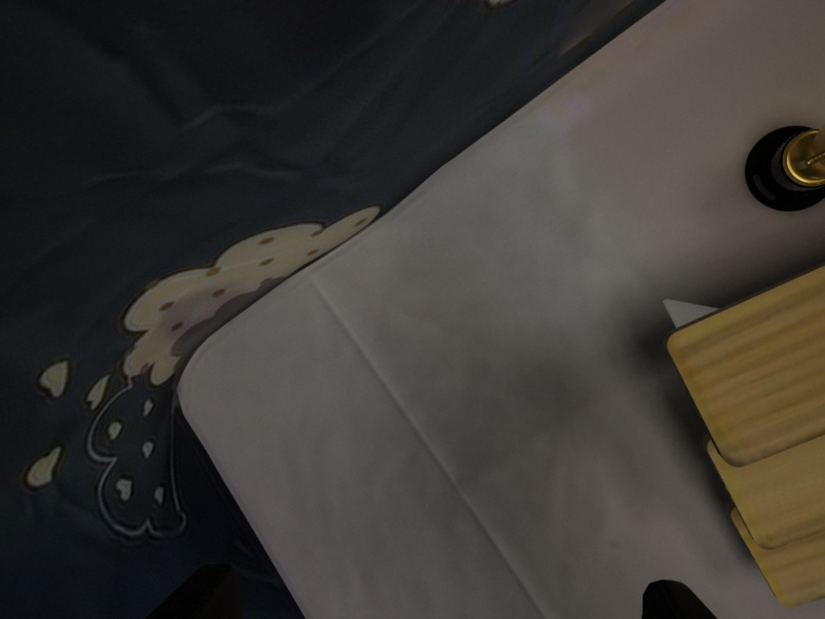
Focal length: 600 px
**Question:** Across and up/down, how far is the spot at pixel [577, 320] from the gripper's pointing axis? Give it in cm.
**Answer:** Right 8.4 centimetres, down 9.7 centimetres

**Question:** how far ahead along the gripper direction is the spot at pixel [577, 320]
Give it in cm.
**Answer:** 27.3 centimetres

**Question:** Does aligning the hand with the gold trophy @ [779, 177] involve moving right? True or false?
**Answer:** True

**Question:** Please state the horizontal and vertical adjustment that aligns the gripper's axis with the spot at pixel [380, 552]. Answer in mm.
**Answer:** Left 39 millimetres, down 257 millimetres

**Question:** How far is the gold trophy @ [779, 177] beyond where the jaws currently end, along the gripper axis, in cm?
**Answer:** 26.8 centimetres

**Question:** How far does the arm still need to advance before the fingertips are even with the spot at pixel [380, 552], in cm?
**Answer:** 22.6 centimetres

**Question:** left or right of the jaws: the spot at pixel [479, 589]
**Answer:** Right

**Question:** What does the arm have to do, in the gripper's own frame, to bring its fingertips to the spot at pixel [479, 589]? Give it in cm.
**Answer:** Right 2.9 centimetres, down 26.6 centimetres, forward 20.7 centimetres

